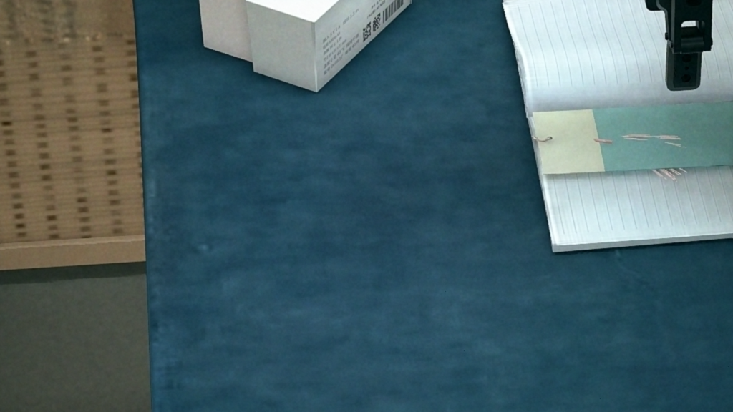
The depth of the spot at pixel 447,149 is 2.02 m.
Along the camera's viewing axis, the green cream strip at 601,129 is 2.00 m out.
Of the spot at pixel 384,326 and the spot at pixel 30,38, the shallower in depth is the spot at pixel 384,326.
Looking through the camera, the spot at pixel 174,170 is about 2.01 m away.
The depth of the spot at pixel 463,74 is 2.08 m.
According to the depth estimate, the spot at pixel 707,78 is 2.04 m from the camera.
